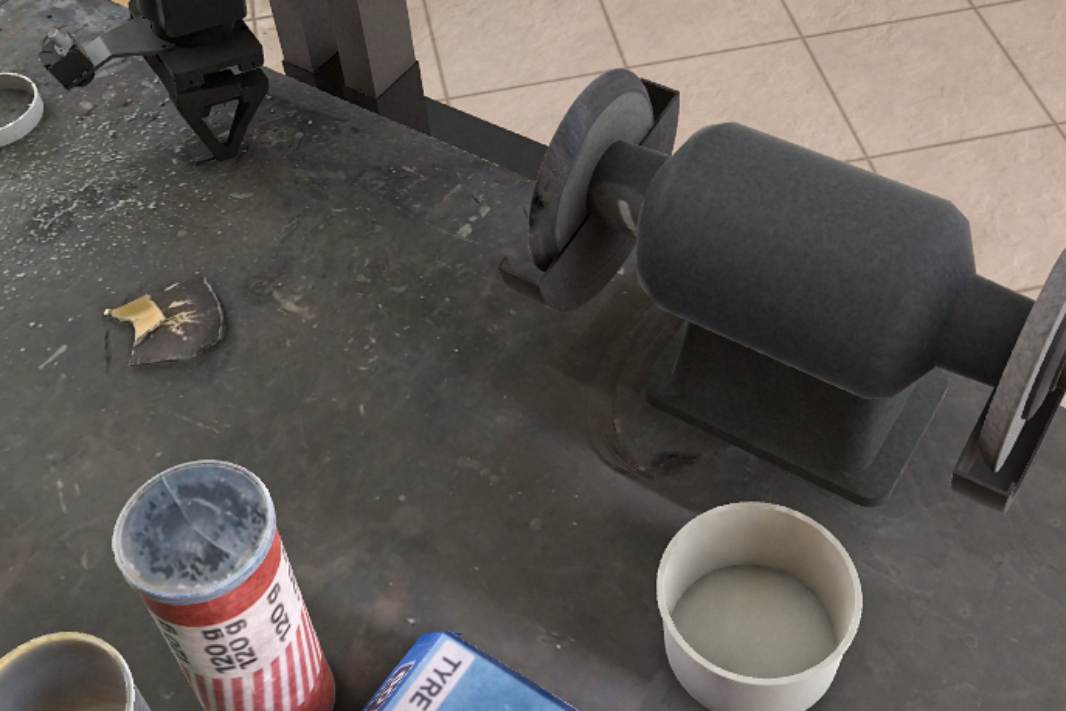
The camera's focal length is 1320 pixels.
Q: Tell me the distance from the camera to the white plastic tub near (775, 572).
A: 74.4 cm.
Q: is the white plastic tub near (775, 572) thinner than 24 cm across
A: Yes.
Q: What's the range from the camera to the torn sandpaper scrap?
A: 89.3 cm.
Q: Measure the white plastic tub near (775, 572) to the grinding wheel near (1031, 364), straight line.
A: 21.0 cm.
